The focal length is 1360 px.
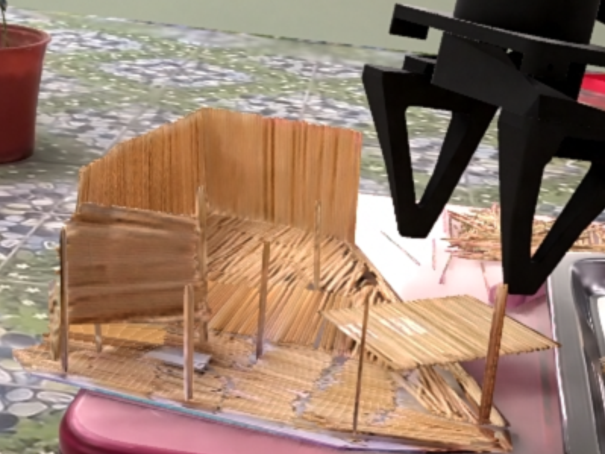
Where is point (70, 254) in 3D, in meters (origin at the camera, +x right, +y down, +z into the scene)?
(-0.092, 0.011, 0.532)

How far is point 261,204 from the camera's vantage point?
739mm

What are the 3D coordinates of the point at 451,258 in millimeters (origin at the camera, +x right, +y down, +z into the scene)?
(83, 18, 764)

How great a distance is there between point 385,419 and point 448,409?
27mm

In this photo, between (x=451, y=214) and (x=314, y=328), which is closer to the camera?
(x=314, y=328)

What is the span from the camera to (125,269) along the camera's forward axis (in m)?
0.543

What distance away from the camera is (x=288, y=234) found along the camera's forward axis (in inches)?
28.55

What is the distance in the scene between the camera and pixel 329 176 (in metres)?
0.726

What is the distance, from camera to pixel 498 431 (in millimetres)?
530

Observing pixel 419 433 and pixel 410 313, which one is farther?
pixel 410 313

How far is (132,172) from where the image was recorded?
2.103ft

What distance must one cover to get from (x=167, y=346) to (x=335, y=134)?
20.2 centimetres

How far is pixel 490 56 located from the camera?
53.8 centimetres

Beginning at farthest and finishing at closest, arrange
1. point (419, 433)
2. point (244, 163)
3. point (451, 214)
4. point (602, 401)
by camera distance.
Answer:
point (451, 214), point (244, 163), point (602, 401), point (419, 433)

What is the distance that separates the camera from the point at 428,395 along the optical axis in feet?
1.787

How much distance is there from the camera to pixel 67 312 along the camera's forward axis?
0.537 meters

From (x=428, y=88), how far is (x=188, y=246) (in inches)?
5.36

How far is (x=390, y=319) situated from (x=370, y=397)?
0.212 feet

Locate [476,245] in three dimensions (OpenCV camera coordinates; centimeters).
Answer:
(9.9, 1.1, 78.0)

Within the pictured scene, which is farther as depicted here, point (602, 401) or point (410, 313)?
point (410, 313)

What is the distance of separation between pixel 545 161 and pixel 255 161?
9.53 inches

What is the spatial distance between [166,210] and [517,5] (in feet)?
0.722

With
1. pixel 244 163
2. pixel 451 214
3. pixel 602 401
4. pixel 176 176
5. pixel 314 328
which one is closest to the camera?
pixel 602 401
